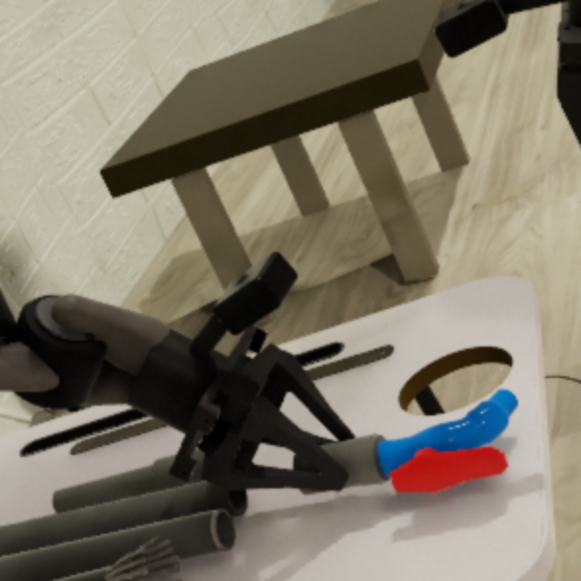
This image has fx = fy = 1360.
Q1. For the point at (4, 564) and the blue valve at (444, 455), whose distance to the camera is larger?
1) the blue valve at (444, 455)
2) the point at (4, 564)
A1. 2

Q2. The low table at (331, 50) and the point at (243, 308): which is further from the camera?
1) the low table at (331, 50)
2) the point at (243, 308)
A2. 1

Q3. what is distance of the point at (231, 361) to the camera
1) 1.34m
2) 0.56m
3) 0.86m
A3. 3

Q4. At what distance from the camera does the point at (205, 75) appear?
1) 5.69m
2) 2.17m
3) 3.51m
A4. 2

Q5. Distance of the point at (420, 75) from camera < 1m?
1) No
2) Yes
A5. 1

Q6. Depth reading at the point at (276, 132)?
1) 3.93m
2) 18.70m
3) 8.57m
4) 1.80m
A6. 4

